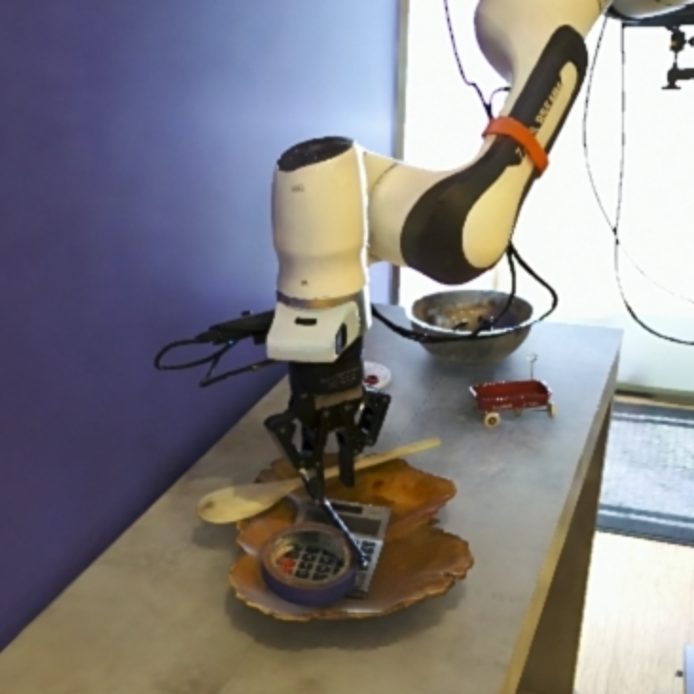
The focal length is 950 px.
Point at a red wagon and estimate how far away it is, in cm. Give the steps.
Location: (533, 387)
Endpoints: (477, 413), (544, 384)
Apparent size = √((544 - 477)² + (413 - 384)²) = 73 px
Physical size ≈ 9.5 cm
Depth = focal length · physical size / apparent size = 950 · 9.5 / 73 = 123.6 cm
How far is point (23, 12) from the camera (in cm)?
80.2
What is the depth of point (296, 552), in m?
0.979
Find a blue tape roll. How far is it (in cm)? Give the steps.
Location: (325, 588)
Endpoints: (261, 564), (358, 564)
Apparent size = 358 - 261 = 97 px
Physical size ≈ 9.4 cm
Depth = focal length · physical size / apparent size = 950 · 9.4 / 97 = 92.1 cm
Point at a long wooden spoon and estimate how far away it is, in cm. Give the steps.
Location: (222, 501)
Endpoints: (195, 509), (287, 494)
Apparent size = √((287 - 195)² + (509 - 494)²) = 93 px
Physical size ≈ 10.2 cm
Depth = focal length · physical size / apparent size = 950 · 10.2 / 93 = 104.2 cm
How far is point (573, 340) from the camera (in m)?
1.498
